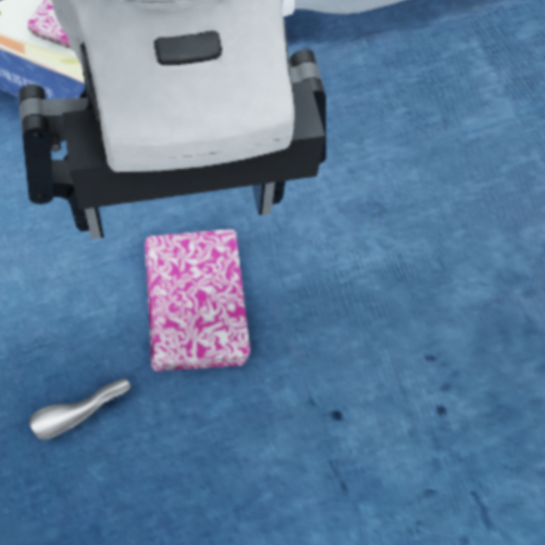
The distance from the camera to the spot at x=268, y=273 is 554 millimetres.
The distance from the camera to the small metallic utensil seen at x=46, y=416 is 494 millimetres.
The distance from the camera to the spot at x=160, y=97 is 281 millimetres.
